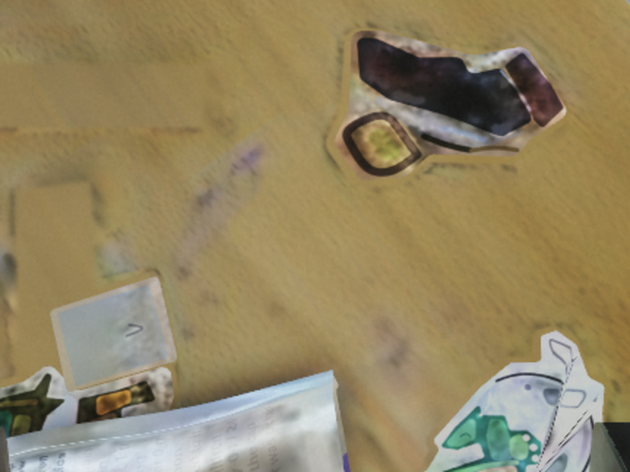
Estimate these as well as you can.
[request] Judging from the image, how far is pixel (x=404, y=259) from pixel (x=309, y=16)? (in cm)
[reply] 8.7cm
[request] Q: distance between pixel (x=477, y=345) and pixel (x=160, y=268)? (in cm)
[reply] 9.2cm
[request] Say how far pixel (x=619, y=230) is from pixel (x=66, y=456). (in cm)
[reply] 16.5cm
